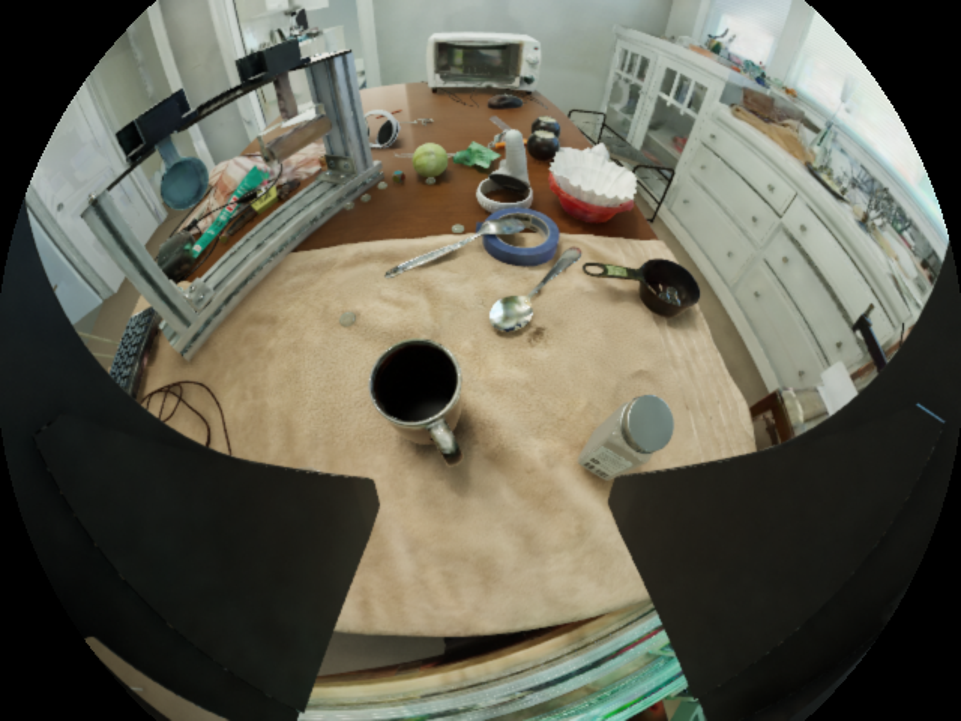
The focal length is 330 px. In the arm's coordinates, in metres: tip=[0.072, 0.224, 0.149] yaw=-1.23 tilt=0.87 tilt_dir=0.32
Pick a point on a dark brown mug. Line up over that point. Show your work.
Dark brown mug: pixel (418, 398)
Going straight down, the gripper lands at: (480, 519)
Offset right in the image ≈ -0.062 m
Offset up in the image ≈ 0.116 m
Image right, in the arm's axes = (cos(yaw), sin(yaw)) = (cos(-1.23), sin(-1.23)) = (0.334, -0.942)
Image up, in the arm's axes = (-sin(yaw), cos(yaw)) = (0.942, 0.334)
Move = offset right × image right + offset up × image up = -0.062 × (0.334, -0.942) + 0.116 × (0.942, 0.334) = (0.089, 0.097) m
Goal = tip + move = (0.072, 0.224) + (0.089, 0.097) = (0.161, 0.321) m
Distance to move = √(0.089² + 0.097²) = 0.132 m
Lined up already (within 0.02 m)? 0.132 ≥ 0.02, so no
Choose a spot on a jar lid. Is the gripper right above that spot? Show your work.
Jar lid: pixel (655, 427)
Going straight down, the gripper lands at: (480, 519)
Offset right in the image ≈ 0.124 m
Offset up in the image ≈ 0.051 m
Image right, in the arm's axes = (cos(yaw), sin(yaw)) = (cos(-1.23), sin(-1.23)) = (0.334, -0.942)
Image up, in the arm's axes = (-sin(yaw), cos(yaw)) = (0.942, 0.334)
Move = offset right × image right + offset up × image up = 0.124 × (0.334, -0.942) + 0.051 × (0.942, 0.334) = (0.089, -0.100) m
Goal = tip + move = (0.072, 0.224) + (0.089, -0.100) = (0.161, 0.124) m
Distance to move = √(0.089² + (-0.100)²) = 0.134 m
Lined up (within 0.02 m)? 0.134 ≥ 0.02, so no
